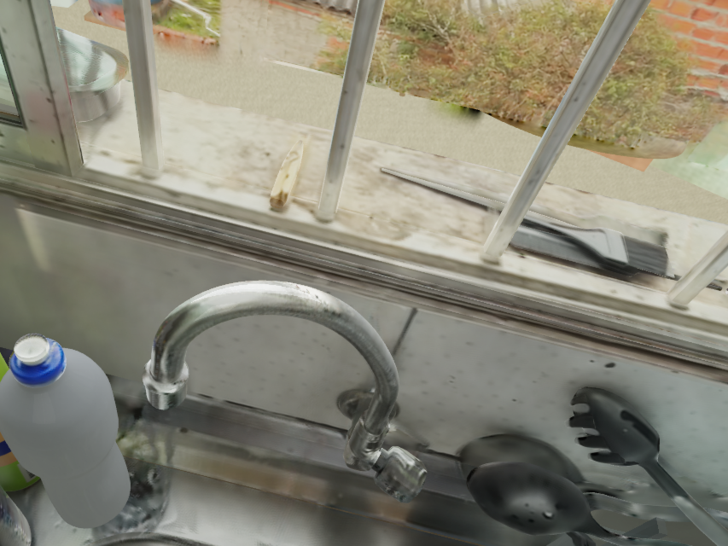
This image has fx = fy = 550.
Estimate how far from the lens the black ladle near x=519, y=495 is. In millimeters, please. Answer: About 405 millimeters.
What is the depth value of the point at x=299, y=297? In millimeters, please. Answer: About 247 millimeters.
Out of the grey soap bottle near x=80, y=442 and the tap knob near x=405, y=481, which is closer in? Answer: The grey soap bottle.
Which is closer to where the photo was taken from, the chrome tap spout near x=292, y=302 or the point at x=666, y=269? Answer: The chrome tap spout near x=292, y=302.
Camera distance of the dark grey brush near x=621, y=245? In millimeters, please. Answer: About 423 millimeters.
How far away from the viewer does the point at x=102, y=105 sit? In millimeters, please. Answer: About 396 millimeters.
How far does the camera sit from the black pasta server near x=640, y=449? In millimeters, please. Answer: About 397 millimeters.
